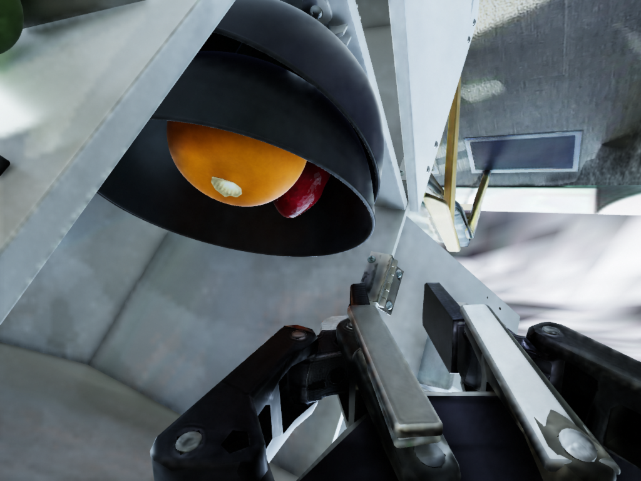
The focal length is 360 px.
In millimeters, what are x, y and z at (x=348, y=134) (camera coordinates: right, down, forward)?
(14, -51, 177)

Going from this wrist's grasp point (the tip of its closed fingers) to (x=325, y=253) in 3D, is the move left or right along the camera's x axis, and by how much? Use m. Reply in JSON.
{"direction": "left", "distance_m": 0.030}

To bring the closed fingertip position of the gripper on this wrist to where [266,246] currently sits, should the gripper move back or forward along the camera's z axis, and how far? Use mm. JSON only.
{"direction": "forward", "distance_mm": 125}

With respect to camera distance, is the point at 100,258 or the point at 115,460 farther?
the point at 100,258

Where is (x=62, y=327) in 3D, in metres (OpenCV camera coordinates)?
(-0.249, 0.084, 0.351)

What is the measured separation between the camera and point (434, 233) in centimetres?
167.9

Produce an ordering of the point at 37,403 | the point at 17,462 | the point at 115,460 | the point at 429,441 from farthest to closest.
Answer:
the point at 37,403, the point at 115,460, the point at 17,462, the point at 429,441

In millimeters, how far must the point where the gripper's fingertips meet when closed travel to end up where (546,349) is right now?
68

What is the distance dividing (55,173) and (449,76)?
35.3 centimetres

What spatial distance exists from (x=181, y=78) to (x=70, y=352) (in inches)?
13.30

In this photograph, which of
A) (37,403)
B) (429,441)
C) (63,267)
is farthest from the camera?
(63,267)

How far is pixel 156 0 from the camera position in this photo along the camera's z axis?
0.400 ft

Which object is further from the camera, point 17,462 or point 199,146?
point 199,146

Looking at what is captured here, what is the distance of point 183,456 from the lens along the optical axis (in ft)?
0.236

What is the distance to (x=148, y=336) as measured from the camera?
14.57 inches

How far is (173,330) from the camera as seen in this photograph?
363 millimetres

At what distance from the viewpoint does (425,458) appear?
0.065 m

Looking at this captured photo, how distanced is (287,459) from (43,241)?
9.77 inches

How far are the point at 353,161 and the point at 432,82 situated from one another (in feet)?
0.527

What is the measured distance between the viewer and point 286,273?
1.151 feet

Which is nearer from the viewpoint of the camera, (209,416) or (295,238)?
(209,416)

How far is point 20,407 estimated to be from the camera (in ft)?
0.558

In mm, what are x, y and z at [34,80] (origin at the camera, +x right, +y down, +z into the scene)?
(-97, -54, 123)

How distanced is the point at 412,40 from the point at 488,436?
8.07 inches

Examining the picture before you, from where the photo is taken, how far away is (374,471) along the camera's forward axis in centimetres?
7.2

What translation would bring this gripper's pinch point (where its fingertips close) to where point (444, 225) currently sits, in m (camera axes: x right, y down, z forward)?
(0.414, -0.079, 1.152)

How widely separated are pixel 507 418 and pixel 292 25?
167mm
